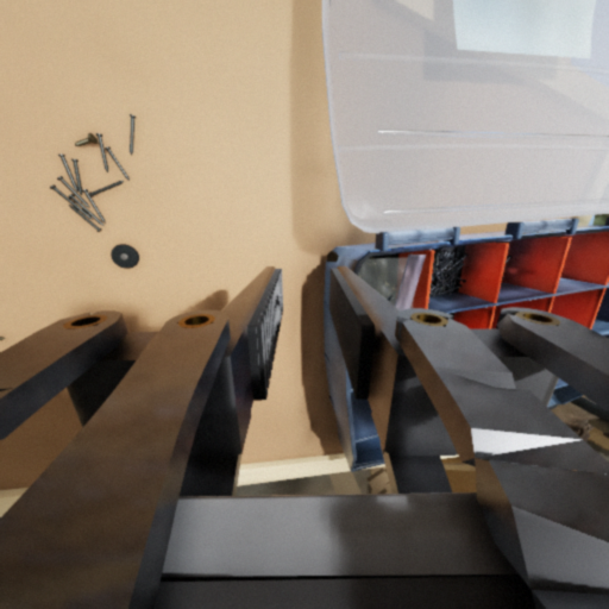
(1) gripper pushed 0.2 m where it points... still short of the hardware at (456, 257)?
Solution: nope
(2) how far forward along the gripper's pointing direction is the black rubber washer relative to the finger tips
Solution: 0.051 m
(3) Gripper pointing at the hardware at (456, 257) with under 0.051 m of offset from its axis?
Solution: nope
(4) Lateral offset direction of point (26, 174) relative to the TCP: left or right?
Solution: left
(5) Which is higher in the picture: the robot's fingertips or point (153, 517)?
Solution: the robot's fingertips
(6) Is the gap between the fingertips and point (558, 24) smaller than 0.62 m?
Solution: yep
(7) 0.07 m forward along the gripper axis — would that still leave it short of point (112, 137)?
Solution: nope
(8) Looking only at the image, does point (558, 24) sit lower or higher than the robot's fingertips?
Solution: higher
